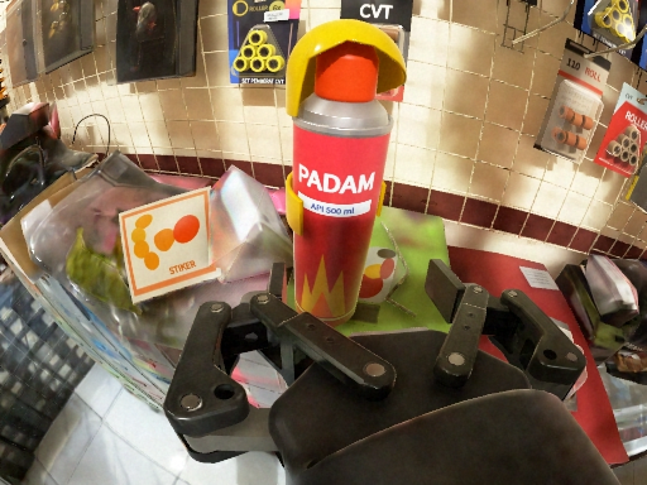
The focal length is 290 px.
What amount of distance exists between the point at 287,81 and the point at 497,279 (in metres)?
0.374

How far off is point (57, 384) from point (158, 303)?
4.522ft

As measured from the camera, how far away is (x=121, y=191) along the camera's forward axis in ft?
1.122

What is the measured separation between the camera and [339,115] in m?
0.128

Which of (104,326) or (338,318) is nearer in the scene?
(338,318)

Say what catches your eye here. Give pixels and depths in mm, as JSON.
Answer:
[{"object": "red extinguisher can", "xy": [331, 283], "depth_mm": 199}]

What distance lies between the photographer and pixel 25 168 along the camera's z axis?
0.945 ft

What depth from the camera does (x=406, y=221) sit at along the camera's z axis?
1.166 feet

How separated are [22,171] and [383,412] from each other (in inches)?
22.42

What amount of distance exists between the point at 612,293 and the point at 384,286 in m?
0.345

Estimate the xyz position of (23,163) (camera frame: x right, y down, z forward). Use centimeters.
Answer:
(-49.4, -13.0, 28.2)

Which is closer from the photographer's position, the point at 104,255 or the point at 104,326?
the point at 104,255

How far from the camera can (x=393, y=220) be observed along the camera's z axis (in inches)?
14.02

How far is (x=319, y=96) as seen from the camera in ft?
0.442

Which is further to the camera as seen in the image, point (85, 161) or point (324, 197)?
point (85, 161)

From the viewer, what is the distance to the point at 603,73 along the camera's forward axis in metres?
0.171

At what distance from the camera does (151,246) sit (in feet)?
0.857

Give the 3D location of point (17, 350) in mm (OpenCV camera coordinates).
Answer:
(-1221, 431, 632)
